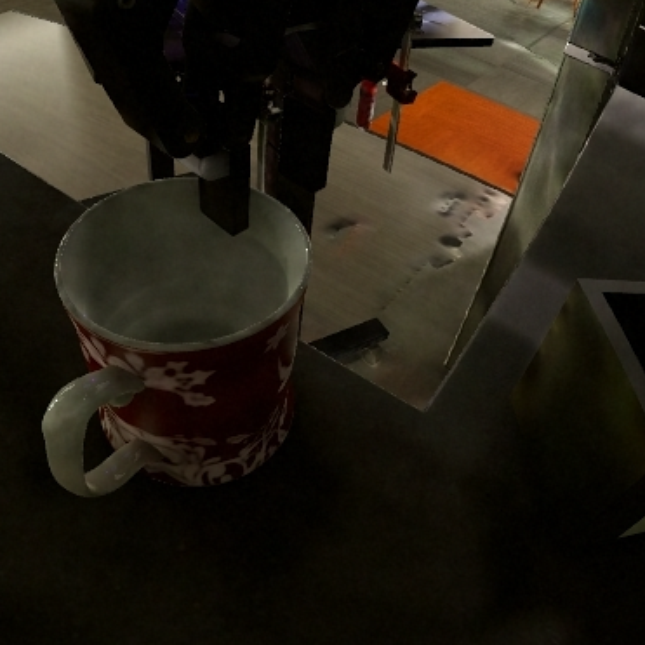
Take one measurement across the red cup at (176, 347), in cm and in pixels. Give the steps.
True size: about 12.7 cm
Endpoints: (166, 483), (190, 177)
Size in the image = sqrt((190 - 166)^2 + (483 - 177)^2) = 307 px
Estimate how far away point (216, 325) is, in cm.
27.2
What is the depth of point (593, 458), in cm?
19.5
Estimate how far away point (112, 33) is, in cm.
11.0
